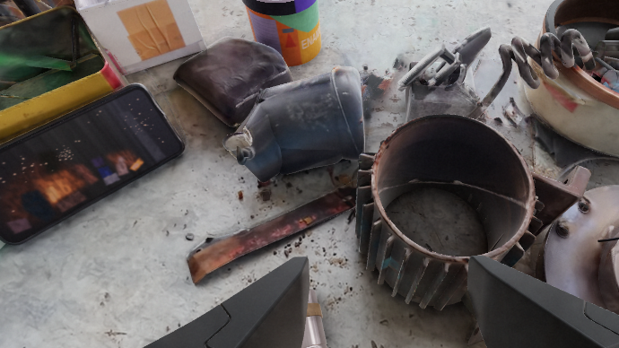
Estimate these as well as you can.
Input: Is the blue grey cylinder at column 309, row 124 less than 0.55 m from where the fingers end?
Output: yes
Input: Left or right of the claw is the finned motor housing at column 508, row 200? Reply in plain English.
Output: Relative to the gripper, the finned motor housing is on the right.
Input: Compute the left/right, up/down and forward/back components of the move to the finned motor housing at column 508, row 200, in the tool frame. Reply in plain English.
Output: The hand-frame displacement from the fingertips to the finned motor housing at column 508, row 200 is 0.117 m to the right, 0.045 m down and 0.197 m forward.
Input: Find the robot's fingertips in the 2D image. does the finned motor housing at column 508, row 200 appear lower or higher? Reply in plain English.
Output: In the 2D image, the finned motor housing at column 508, row 200 appears higher than the robot's fingertips.
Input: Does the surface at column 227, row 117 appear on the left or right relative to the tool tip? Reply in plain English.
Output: In the photo, the surface at column 227, row 117 is found to the left of the gripper.
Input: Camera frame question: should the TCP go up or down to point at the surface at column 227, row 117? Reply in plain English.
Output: To face the surface at column 227, row 117 head-on, the arm should shift in its camera frame up.
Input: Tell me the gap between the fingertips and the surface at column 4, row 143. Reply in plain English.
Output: From the fingertips, the distance to the surface at column 4, row 143 comes to 0.384 m.
